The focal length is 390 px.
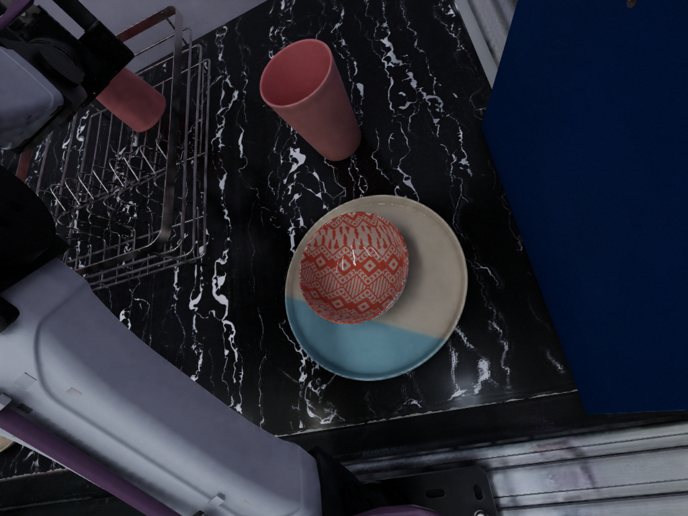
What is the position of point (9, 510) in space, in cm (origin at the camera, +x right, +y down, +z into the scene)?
(-46.4, 34.9, 53.6)

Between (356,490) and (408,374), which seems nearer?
(356,490)

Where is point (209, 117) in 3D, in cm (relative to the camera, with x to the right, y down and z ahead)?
(-22.3, -23.5, 64.5)

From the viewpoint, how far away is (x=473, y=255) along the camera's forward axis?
1.339ft

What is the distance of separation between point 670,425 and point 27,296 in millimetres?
430

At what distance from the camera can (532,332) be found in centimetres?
36.5

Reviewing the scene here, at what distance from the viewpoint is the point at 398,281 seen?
39.7 centimetres

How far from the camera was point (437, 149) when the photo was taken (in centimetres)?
46.5

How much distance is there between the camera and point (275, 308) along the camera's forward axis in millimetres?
480

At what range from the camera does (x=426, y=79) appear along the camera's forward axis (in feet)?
1.65

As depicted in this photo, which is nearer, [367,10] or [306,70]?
[306,70]

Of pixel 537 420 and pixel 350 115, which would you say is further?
pixel 350 115

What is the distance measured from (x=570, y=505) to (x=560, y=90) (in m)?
0.32

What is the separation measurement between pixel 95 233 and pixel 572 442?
28.78 inches

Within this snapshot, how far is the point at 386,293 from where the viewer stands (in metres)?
0.41

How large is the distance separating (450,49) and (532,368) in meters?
0.40

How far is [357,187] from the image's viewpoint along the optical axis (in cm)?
49.1

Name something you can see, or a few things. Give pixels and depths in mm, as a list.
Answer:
- metal wire dish rack [130, 31]: 611 mm
- pink cup [320, 96]: 398 mm
